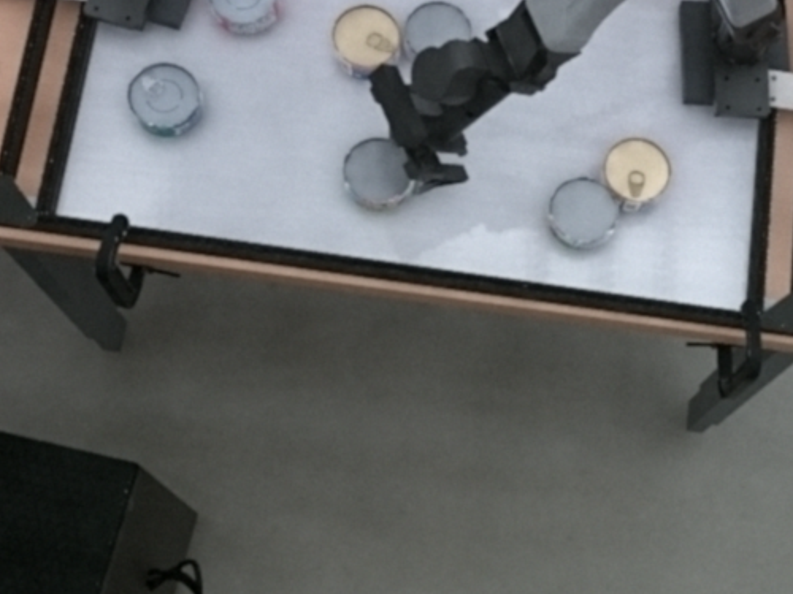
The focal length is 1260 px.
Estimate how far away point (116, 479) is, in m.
1.69
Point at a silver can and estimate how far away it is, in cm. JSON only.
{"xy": [592, 219], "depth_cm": 153.6}
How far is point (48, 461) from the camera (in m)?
1.68
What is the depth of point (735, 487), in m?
2.36
